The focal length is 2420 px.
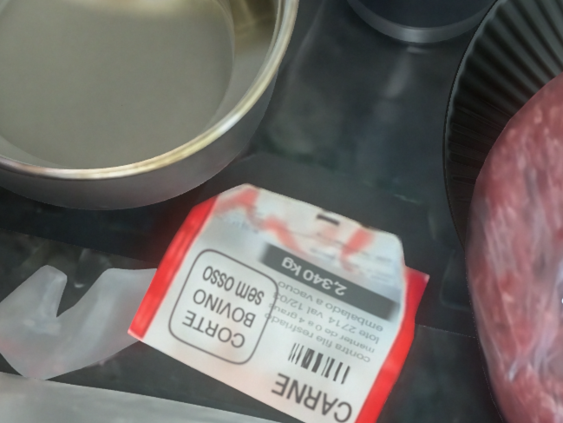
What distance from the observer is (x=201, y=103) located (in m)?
1.113

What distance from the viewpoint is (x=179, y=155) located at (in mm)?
977

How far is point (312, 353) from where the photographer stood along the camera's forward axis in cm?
105.8

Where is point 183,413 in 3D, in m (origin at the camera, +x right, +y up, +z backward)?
(-0.043, -0.087, -1.052)

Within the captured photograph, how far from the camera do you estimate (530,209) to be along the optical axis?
3.345 ft

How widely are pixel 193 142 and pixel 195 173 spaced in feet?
0.181

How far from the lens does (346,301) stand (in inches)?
41.94

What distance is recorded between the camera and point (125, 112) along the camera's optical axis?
1113 mm

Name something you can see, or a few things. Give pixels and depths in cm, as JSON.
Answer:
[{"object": "crumpled plastic scrap", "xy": [93, 336], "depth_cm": 106.0}]

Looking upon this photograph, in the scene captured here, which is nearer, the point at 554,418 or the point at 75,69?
the point at 554,418

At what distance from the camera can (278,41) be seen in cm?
98.9

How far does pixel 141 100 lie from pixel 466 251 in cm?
17.4

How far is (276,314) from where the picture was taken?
1061mm

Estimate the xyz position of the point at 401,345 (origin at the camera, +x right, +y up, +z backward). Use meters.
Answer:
(0.053, -0.059, -1.061)

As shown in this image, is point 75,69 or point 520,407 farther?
point 75,69

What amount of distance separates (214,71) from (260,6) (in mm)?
54

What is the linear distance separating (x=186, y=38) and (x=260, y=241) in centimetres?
11.0
